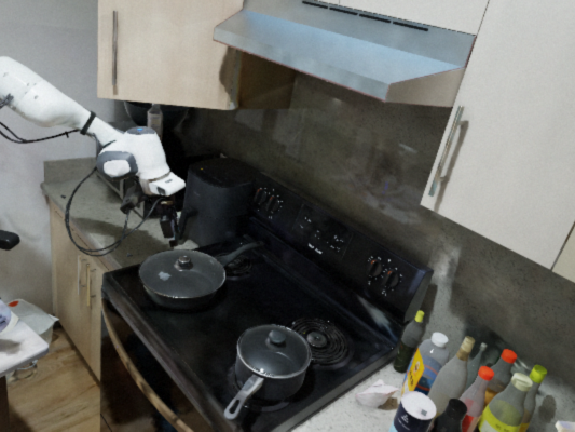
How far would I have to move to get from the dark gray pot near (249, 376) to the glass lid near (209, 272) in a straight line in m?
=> 0.41 metres
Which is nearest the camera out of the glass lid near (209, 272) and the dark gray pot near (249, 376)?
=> The dark gray pot
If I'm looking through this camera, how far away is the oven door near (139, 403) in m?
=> 1.44 metres
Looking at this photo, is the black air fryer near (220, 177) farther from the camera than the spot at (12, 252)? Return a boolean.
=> False
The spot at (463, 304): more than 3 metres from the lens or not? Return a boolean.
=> False
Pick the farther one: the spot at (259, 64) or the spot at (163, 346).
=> The spot at (259, 64)
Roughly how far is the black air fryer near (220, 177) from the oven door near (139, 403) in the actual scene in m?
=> 0.82 metres
